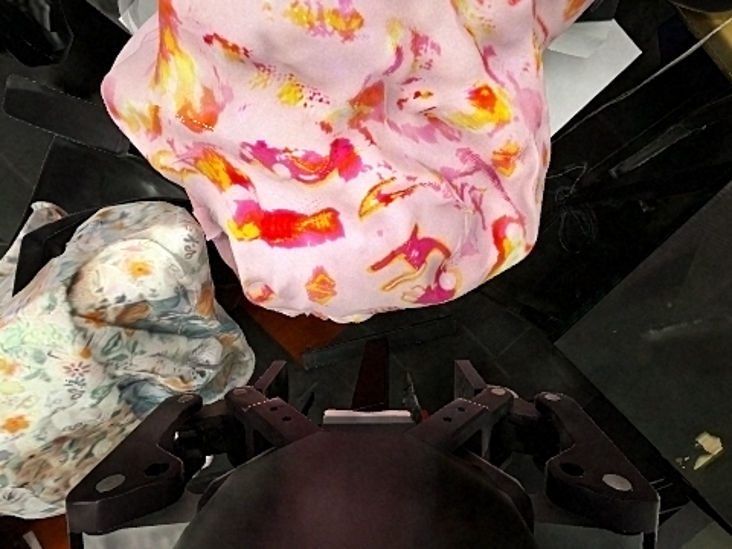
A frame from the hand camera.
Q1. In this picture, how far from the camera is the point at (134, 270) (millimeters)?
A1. 354 millimeters.

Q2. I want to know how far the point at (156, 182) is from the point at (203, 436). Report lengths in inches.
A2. 33.5 inches.

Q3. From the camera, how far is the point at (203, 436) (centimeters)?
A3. 13.5 centimeters.

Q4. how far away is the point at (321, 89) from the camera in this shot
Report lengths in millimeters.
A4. 264 millimeters.

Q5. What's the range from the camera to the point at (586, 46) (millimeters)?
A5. 621 millimeters.

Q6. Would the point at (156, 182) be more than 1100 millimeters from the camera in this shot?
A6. No.

